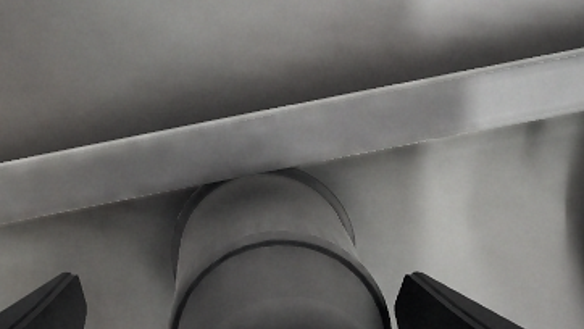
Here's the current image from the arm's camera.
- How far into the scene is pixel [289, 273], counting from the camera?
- about 9.6 cm
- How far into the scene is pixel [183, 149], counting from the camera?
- about 12.5 cm
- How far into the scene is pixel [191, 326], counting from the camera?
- about 9.7 cm
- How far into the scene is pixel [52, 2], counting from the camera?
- about 14.6 cm
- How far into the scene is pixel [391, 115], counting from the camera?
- about 12.9 cm
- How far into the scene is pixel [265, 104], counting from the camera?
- about 15.6 cm
